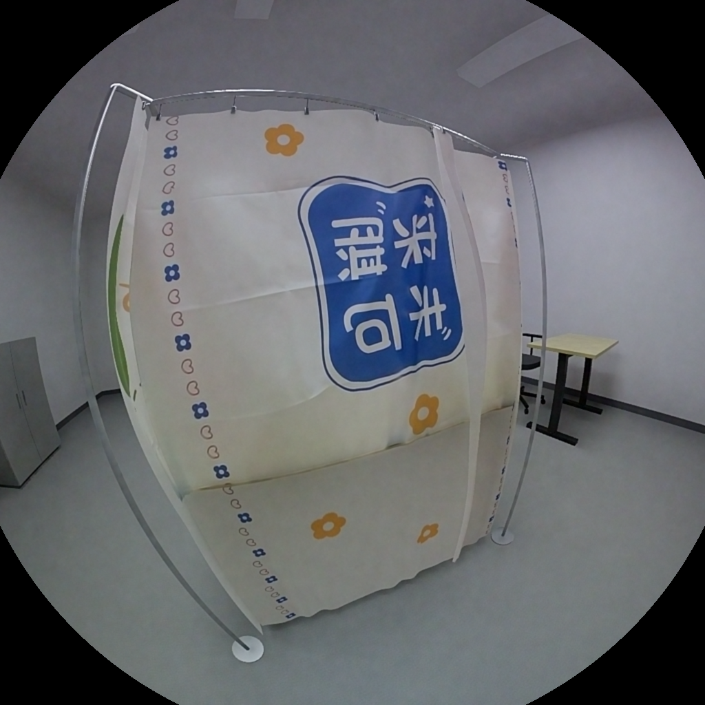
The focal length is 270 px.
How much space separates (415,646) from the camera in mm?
507

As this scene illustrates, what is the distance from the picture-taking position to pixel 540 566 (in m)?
0.70

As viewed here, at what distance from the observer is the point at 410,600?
71.8 cm

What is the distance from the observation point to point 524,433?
184.9 centimetres

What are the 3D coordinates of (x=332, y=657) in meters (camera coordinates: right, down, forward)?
(-0.068, 1.024, 0.487)

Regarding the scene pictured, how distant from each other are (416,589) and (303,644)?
49.5 cm

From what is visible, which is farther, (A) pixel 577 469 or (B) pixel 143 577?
(A) pixel 577 469

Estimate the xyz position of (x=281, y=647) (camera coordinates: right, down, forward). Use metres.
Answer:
(-0.247, 1.031, 0.513)

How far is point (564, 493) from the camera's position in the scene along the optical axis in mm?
1082

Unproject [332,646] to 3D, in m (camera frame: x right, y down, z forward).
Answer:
(-0.070, 1.016, 0.532)

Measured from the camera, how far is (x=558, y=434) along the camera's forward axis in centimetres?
165.1

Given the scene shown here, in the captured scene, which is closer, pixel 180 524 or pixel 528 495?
pixel 180 524

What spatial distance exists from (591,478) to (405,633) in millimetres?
1445

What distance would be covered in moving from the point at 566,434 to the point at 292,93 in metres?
2.53

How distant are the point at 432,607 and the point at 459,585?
0.507 feet

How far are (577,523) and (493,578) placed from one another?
584mm

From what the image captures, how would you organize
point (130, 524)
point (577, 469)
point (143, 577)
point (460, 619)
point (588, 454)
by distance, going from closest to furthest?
point (460, 619) < point (143, 577) < point (130, 524) < point (577, 469) < point (588, 454)

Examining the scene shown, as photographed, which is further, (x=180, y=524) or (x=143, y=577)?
(x=180, y=524)

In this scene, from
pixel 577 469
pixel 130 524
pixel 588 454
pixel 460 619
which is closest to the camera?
pixel 460 619

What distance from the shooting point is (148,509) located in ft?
3.74

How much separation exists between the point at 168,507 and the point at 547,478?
236.4cm

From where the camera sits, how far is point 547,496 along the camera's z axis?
1.11 meters

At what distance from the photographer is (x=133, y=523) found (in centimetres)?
98.9
